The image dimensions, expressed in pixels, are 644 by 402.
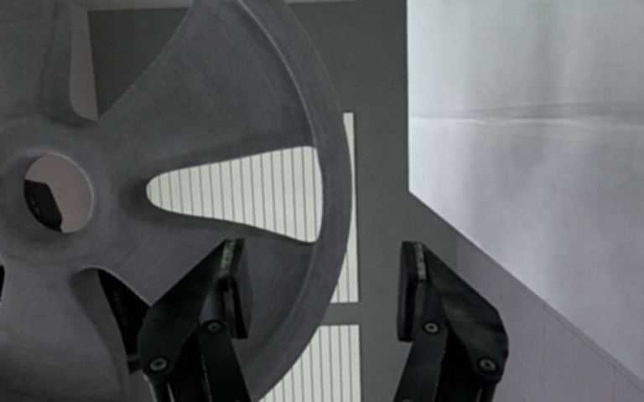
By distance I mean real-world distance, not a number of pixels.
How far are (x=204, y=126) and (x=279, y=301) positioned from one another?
10.2 cm

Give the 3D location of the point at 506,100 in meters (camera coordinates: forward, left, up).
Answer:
(0.482, -0.173, 0.094)

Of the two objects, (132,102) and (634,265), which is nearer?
(132,102)

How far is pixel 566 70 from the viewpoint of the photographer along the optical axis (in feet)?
1.18

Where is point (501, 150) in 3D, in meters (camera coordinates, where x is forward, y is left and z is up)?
(0.498, -0.175, 0.049)

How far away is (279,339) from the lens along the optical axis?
257 millimetres

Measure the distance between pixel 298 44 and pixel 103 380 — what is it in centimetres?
21.4

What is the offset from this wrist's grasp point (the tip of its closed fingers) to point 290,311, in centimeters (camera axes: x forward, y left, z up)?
(9.4, 1.7, -3.5)

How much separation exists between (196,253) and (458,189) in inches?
18.59

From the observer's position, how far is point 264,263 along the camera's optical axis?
27.7 cm

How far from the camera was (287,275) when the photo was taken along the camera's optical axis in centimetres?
27.7

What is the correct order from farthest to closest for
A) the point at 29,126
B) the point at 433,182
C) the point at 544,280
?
the point at 433,182
the point at 544,280
the point at 29,126

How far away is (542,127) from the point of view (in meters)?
0.40

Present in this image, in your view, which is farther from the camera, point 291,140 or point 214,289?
point 291,140

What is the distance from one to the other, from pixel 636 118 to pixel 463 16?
37.8 cm

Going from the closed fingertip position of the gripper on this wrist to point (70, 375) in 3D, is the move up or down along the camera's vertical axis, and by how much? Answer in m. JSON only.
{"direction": "down", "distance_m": 0.075}

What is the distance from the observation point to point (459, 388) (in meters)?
0.11

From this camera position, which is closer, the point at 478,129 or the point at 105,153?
the point at 105,153

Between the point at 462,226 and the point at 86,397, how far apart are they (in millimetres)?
486

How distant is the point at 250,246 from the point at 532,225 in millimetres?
266

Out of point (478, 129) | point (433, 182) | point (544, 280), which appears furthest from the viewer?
point (433, 182)

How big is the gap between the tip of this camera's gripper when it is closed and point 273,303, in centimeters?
11.2

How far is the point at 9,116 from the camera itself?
0.782 feet

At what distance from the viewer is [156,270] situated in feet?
0.85

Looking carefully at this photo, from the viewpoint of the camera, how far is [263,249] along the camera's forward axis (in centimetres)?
27.6

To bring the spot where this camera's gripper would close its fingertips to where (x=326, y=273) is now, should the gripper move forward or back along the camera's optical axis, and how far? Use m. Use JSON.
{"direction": "forward", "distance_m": 0.069}

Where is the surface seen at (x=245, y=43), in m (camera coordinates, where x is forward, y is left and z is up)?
(0.259, 0.039, 0.080)
